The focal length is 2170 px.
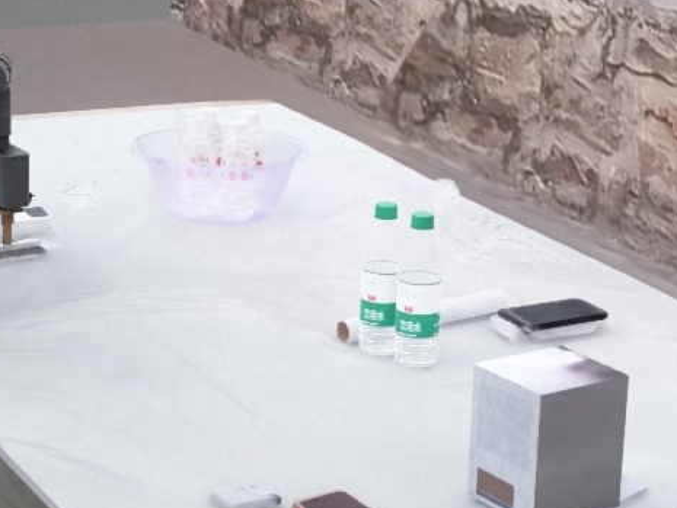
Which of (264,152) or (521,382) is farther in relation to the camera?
(264,152)

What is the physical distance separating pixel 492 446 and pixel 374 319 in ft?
1.867

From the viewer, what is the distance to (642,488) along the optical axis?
2.697 meters

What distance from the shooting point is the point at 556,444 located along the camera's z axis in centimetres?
255.3

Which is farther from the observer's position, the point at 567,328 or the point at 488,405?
the point at 567,328

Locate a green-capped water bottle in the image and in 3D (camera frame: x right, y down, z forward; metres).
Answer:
[414, 313], at (0.108, 0.085, 3.090)

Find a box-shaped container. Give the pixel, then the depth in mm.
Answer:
(529,440), 2546 mm

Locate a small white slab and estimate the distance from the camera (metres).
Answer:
(254, 499), 2.602 metres

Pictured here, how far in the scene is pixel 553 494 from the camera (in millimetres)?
2571

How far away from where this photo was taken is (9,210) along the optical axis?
349.5cm

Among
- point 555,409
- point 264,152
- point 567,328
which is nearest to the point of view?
point 555,409

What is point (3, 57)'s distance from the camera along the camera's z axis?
344.6 centimetres

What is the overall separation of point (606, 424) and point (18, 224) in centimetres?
141.7

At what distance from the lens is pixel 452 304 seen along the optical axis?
3.312m

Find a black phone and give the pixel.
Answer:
[556,316]

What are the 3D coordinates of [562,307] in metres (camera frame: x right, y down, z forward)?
(0.342, 0.082, 3.310)

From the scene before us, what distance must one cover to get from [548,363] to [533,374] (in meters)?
0.049

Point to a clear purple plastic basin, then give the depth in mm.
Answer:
(195, 198), 3755 mm

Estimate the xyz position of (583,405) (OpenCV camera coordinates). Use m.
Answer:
(0.289, 0.179, 2.561)

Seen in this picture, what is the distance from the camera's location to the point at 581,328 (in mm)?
3287

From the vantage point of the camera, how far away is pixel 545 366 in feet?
8.580
